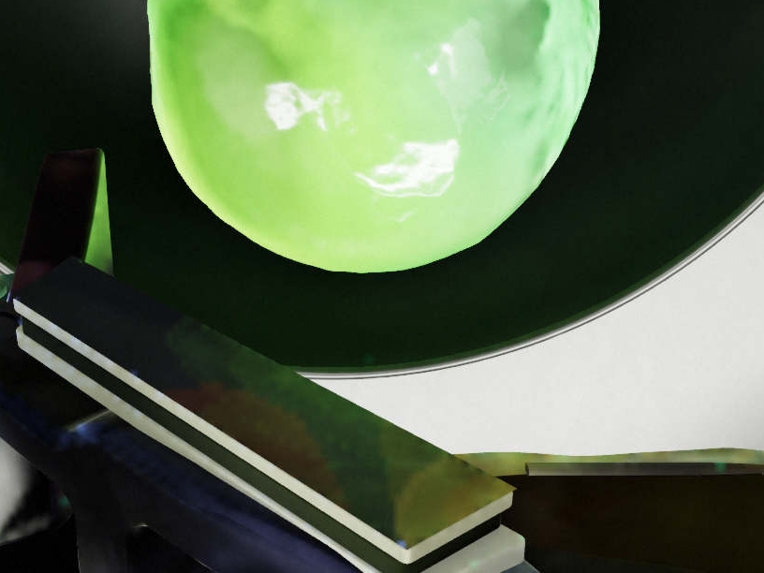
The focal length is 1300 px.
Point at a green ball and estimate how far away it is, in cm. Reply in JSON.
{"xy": [357, 26], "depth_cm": 19.3}
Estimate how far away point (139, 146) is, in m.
0.264
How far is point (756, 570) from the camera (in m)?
0.092
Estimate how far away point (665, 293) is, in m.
0.316
